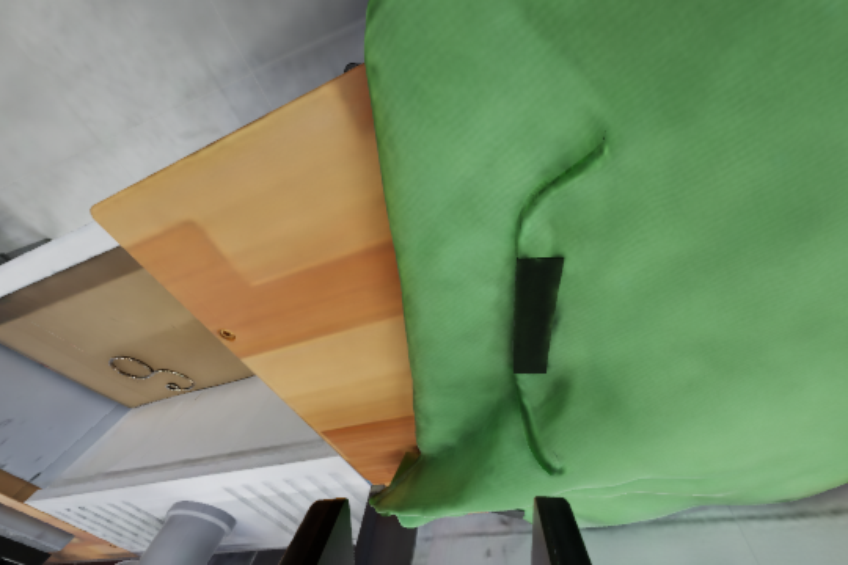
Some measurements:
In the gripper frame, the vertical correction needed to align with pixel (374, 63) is 10 centimeters up.
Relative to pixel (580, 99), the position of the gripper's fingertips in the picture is lower.
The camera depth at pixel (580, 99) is 8 centimeters.
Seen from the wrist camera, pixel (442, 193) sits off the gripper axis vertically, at 7 centimeters up.
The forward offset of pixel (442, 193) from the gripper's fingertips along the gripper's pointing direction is 3 centimeters.
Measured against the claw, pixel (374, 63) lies left.
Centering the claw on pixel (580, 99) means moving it 3 centimeters to the right and 10 centimeters up.
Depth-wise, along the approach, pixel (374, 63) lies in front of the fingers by 2 centimeters.
